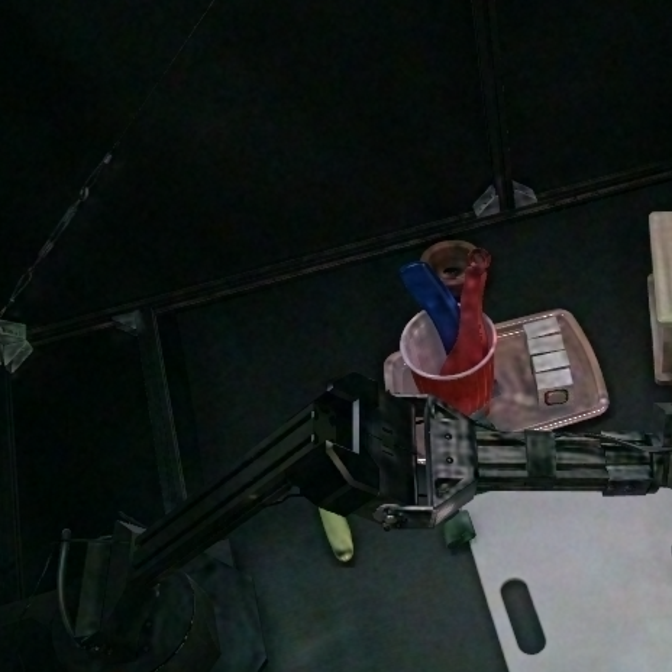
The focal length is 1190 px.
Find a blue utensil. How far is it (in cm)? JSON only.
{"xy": [445, 312], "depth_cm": 118.1}
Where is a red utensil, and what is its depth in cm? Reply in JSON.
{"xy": [465, 358], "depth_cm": 119.3}
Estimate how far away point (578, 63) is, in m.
1.29
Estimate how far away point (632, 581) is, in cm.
111.8
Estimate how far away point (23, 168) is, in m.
1.19
